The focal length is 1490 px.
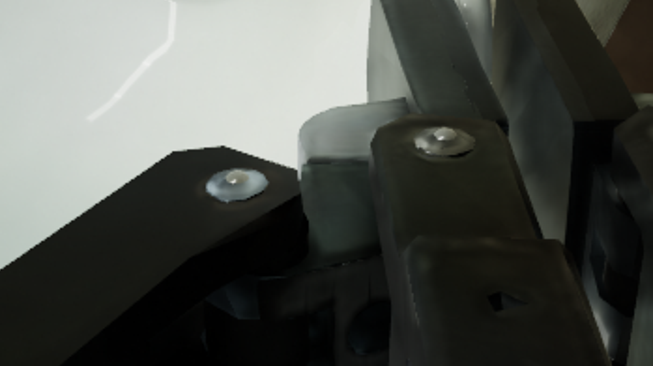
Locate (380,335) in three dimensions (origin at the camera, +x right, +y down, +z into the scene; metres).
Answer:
(0.005, 0.013, 0.130)

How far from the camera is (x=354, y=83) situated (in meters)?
0.211

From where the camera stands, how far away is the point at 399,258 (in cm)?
11.1

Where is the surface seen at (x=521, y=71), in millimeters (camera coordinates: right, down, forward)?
(20, -12, 156)

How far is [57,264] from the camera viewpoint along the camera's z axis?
0.110 metres

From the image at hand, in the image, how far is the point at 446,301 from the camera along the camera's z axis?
10.0 cm

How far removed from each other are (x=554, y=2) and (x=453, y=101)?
27mm

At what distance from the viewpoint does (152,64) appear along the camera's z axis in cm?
23.6

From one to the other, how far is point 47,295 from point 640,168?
0.050 m

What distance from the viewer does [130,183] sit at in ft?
0.395

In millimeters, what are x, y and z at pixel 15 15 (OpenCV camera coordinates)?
(-50, -27, 236)

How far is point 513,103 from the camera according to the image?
0.159m

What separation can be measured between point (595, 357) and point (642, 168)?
34mm

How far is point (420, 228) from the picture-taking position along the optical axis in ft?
0.378

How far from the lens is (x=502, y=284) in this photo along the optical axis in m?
0.102
